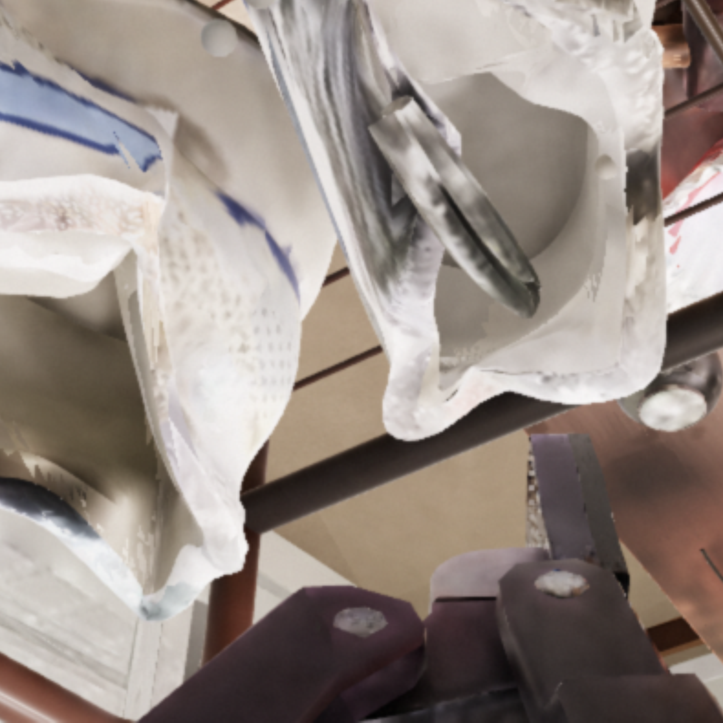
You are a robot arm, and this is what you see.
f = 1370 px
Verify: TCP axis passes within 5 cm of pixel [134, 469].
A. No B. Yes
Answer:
A
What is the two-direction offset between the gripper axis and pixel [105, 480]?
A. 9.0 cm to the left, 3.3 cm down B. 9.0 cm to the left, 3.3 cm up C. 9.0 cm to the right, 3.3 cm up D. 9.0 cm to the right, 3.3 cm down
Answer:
A
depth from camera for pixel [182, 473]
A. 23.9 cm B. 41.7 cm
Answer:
A
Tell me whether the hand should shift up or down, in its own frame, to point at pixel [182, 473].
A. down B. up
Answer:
A
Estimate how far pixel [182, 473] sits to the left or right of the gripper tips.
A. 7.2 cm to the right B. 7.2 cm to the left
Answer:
B
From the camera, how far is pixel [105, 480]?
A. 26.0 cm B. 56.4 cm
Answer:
A
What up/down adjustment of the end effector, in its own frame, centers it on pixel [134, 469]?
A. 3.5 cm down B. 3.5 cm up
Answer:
A
